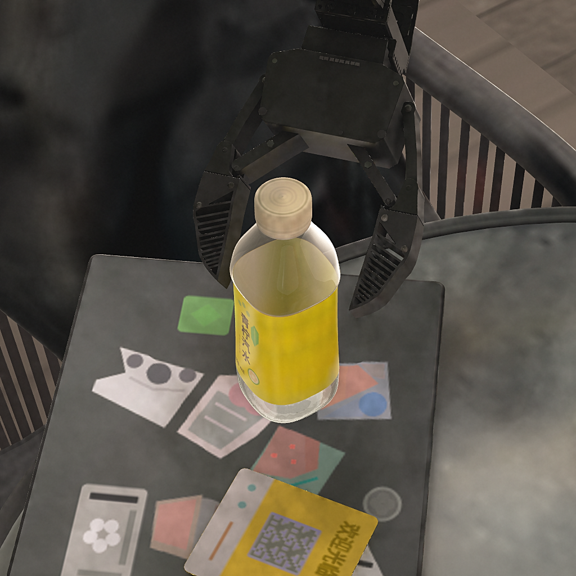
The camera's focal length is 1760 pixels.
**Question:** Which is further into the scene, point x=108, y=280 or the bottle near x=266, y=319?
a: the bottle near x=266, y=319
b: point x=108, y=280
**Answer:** b

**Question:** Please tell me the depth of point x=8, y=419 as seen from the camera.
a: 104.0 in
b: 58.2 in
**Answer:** b

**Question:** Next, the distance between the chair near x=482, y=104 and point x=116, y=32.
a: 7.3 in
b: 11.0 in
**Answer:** b

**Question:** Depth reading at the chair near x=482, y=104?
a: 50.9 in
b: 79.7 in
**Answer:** a

